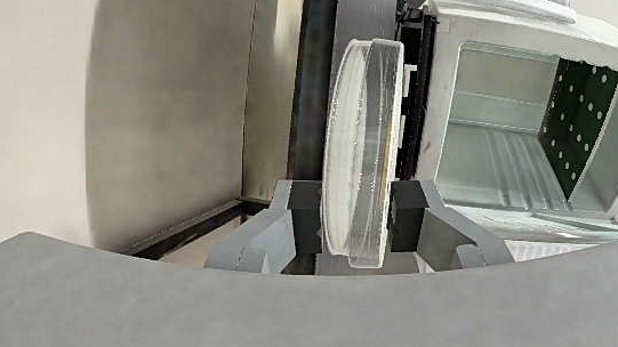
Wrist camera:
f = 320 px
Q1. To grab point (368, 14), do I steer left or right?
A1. Right.

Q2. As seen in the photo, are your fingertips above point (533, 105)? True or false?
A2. False.

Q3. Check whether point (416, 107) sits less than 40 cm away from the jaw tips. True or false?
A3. True.

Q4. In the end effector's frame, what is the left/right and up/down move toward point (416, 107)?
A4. 9.9 cm right, 8.4 cm down.

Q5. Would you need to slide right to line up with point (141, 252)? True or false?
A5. False.

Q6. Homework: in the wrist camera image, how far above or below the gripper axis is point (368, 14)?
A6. 5.3 cm up.

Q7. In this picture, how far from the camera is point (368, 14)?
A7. 17.1 cm.

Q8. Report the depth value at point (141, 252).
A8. 19.8 cm.

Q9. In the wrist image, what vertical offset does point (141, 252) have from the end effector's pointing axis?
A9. 10.0 cm down.

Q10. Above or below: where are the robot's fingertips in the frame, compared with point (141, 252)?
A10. Above.

